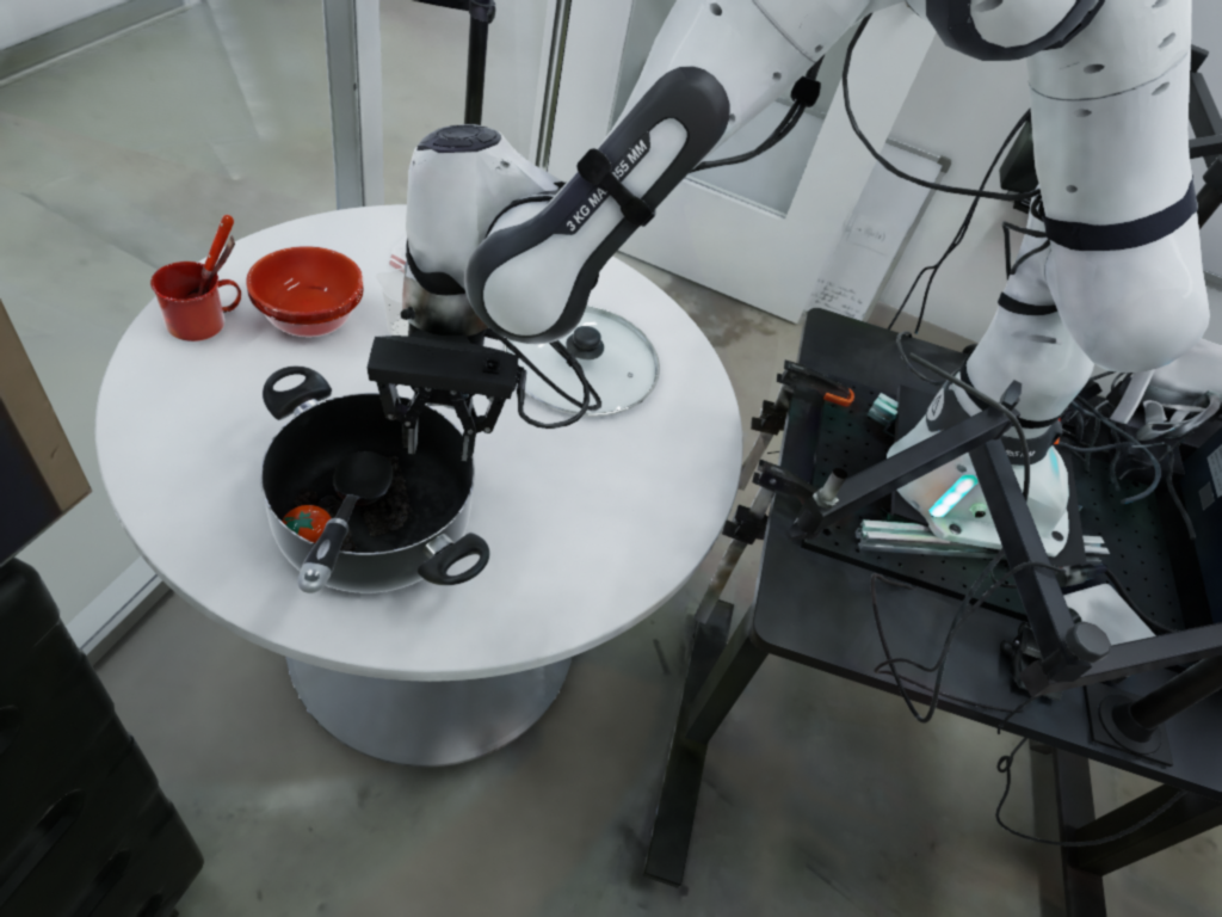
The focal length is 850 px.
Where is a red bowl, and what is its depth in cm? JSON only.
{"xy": [331, 275], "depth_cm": 130.9}
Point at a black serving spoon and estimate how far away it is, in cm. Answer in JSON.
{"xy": [363, 487], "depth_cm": 109.9}
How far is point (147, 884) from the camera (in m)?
1.203
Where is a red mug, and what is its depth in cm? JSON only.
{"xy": [189, 325], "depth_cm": 119.5}
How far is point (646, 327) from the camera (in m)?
1.424
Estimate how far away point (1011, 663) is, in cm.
92.3
